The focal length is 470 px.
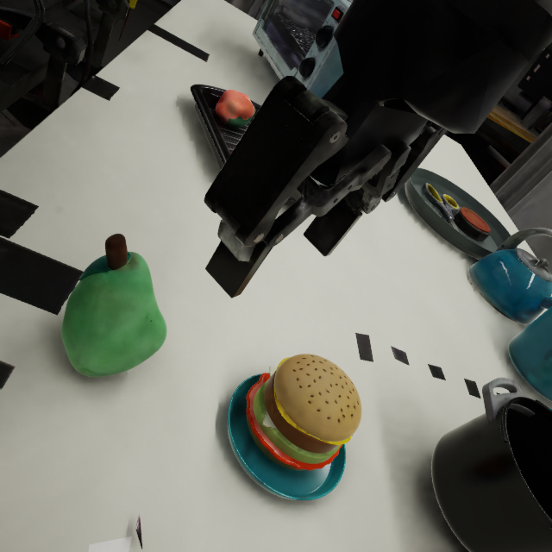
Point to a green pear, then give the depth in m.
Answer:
(120, 322), 0.285 m

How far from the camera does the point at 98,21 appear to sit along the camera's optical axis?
71.1 cm

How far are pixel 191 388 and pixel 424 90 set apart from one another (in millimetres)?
255

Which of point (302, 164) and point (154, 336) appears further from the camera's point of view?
point (154, 336)

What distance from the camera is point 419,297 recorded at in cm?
62.1

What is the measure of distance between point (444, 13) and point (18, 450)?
0.29 metres

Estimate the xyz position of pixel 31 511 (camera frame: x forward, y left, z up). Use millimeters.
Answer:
(242, 125, -121)

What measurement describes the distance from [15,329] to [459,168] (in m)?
1.20

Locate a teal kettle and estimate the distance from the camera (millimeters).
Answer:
(492, 276), 717 millimeters

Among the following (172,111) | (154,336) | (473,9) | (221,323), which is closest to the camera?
(473,9)

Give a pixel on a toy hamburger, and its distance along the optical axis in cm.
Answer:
(323, 405), 30.8 cm

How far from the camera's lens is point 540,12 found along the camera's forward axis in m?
0.15

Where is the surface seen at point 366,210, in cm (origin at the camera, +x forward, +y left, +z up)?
(27.6, -5.3, 3.9)

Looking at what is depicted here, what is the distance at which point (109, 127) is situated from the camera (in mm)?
537

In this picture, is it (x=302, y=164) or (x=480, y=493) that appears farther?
(x=480, y=493)

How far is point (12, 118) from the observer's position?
173.2cm

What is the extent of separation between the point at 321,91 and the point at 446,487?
0.68m

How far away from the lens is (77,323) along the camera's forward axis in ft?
0.94

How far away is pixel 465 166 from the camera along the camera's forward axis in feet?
4.30

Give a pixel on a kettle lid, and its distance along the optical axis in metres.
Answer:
(531, 260), 0.710 metres

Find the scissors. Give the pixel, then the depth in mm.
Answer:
(446, 202), 933 mm

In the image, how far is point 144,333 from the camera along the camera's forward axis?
0.983 feet
